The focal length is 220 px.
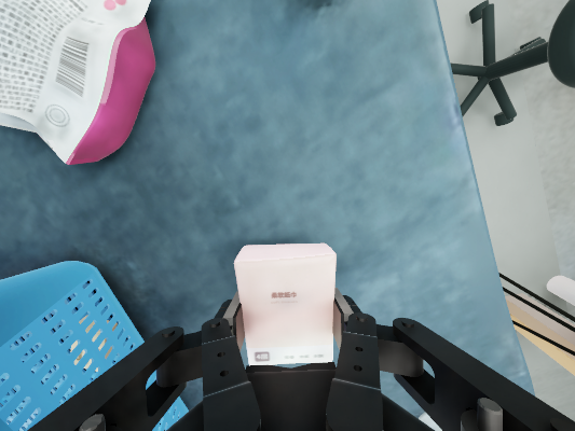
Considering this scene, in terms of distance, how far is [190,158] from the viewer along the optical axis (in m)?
0.15

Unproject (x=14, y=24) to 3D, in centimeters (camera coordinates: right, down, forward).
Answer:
(-12.1, -8.5, 9.7)

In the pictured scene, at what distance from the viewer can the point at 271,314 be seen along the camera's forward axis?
0.414 ft

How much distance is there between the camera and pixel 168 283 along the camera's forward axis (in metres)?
0.18

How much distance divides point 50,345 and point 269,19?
216 millimetres

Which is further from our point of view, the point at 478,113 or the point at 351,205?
the point at 478,113

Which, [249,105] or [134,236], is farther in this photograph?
[134,236]

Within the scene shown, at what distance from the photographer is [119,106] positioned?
122 millimetres

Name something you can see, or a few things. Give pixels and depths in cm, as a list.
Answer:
- pale pink box (292, 313): 12.6 cm

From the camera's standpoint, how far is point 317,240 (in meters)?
0.17

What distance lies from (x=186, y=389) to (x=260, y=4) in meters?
0.31

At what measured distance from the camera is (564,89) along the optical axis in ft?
2.72

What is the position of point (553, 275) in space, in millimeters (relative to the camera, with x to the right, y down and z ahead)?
(1260, 284, 1066)

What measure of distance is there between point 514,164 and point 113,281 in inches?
51.29

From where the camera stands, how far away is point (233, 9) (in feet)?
0.42

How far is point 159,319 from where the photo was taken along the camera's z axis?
189 millimetres

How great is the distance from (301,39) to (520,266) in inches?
57.21

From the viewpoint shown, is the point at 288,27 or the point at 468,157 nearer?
the point at 288,27
